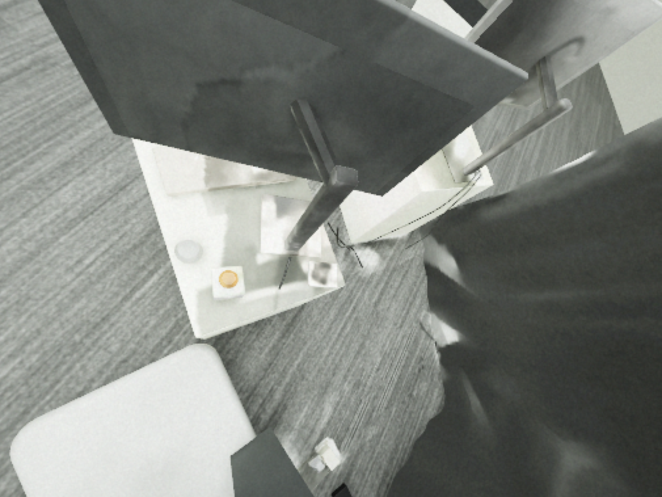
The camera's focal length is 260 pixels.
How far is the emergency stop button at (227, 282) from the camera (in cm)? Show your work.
Actual size ≈ 6.6 cm
Edges: (212, 284), (243, 281)
Size in pixels = √((243 - 212)² + (284 - 281)²) = 31 px
Distance from the camera = focal length × actual size / size in pixels = 260 × 6.6 / 31 = 55.4 cm
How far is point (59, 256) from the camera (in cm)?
94.5
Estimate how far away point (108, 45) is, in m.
0.336
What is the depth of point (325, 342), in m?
1.248
